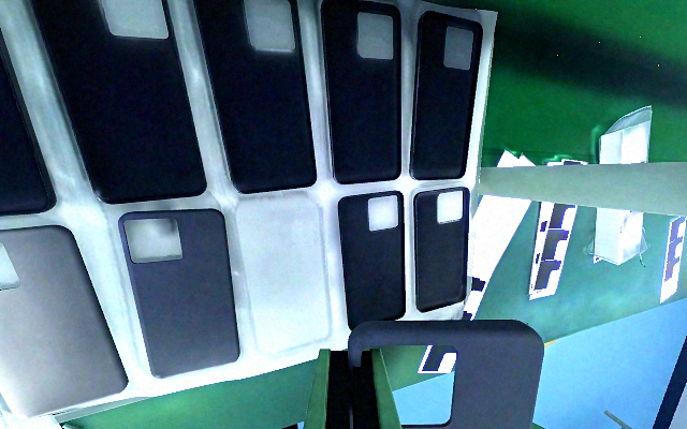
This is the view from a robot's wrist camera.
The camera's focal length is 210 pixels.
straight-line distance the white tray at column 309, row 277 to the black phone case at column 144, row 104 - 21.4 centimeters
range to pixel column 380, row 64 - 22.3 centimeters
the white tray at column 309, row 277 distance from viewpoint - 24.1 centimeters
the phone cases at column 74, row 337 depth - 18.5 centimeters
closer to camera (the off-white post at column 553, row 186 vs the black phone case at column 144, row 104) - The black phone case
measured depth of pixel column 59, row 88 - 15.5 centimeters
lens-to-pixel column 74, row 374 distance - 19.1 centimeters
